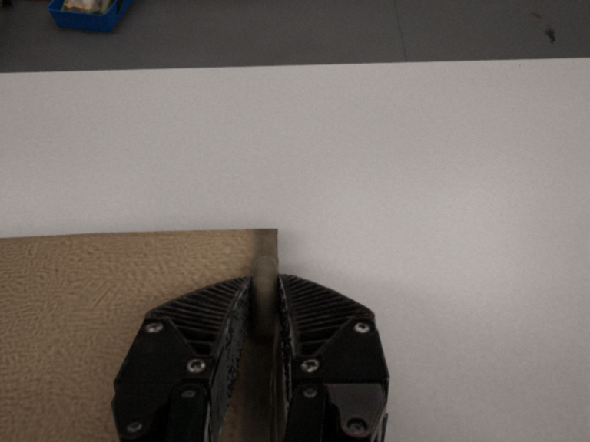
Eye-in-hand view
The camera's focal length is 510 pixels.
Along the viewing direction, how far away is the blue bin @ [74, 18]? Tell me briefly.
Around 1686 mm.
Is the spot at pixel [498, 90] further back in the scene than the spot at pixel [190, 45]? Yes or no?
no
How far from the camera would you say the spot at pixel [586, 349] is? Answer in a sentence.
That's 211 mm.
